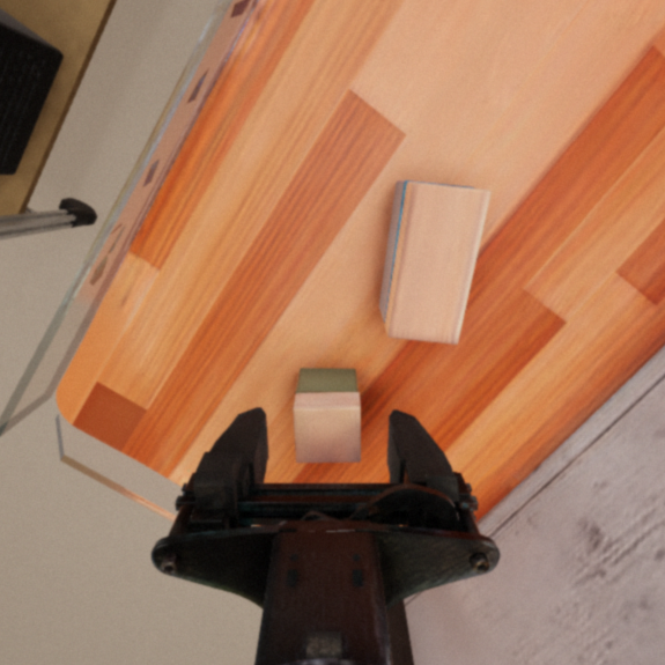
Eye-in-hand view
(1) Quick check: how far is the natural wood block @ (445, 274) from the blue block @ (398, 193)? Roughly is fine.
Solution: around 4 centimetres
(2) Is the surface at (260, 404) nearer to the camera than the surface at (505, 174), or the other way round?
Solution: the surface at (505, 174)
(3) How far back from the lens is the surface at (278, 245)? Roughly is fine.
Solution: around 21 centimetres
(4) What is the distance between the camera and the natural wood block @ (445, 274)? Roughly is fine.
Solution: around 17 centimetres
